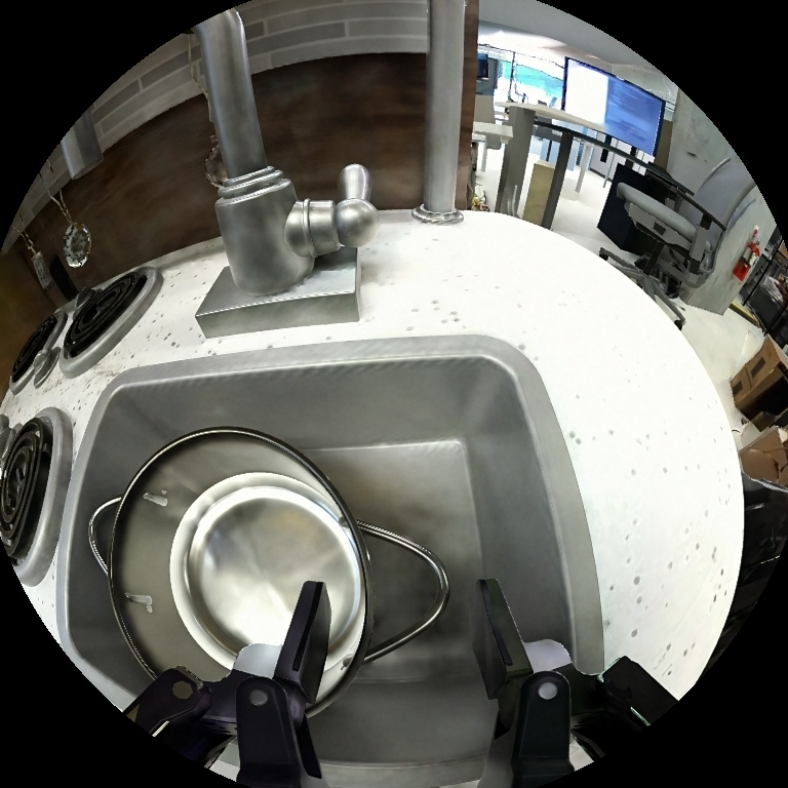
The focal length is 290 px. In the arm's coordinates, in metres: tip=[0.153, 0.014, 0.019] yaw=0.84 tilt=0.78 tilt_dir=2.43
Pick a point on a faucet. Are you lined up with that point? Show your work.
Faucet: at (264, 280)
Where the gripper would land if lowered vertically: (400, 585)
Gap right in the image ≈ -0.062 m
Gap up in the image ≈ 0.120 m
Image right, in the arm's axes = (cos(yaw), sin(yaw)) = (cos(0.84), sin(0.84)) = (0.667, 0.745)
Image up, in the arm's axes = (-sin(yaw), cos(yaw)) = (-0.745, 0.667)
Move = gap right · image right + gap up · image up = -0.062 · (0.667, 0.745) + 0.120 · (-0.745, 0.667) = (-0.131, 0.034) m
New position = tip + move = (0.153, 0.014) + (-0.131, 0.034) = (0.022, 0.048) m
Length of the move = √((-0.131)² + 0.034²) = 0.135 m
Lined up (within 0.02 m)? 0.135 ≥ 0.02, so no
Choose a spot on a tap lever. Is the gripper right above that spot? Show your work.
Tap lever: at (355, 195)
Where the gripper would land if lowered vertically: (400, 585)
Gap right in the image ≈ -0.022 m
Gap up in the image ≈ 0.163 m
Image right, in the arm's axes = (cos(yaw), sin(yaw)) = (cos(0.84), sin(0.84)) = (0.667, 0.745)
Image up, in the arm's axes = (-sin(yaw), cos(yaw)) = (-0.745, 0.667)
Move = gap right · image right + gap up · image up = -0.022 · (0.667, 0.745) + 0.163 · (-0.745, 0.667) = (-0.136, 0.092) m
New position = tip + move = (0.153, 0.014) + (-0.136, 0.092) = (0.017, 0.106) m
Length of the move = √((-0.136)² + 0.092²) = 0.164 m
Lined up (within 0.02 m)? 0.164 ≥ 0.02, so no
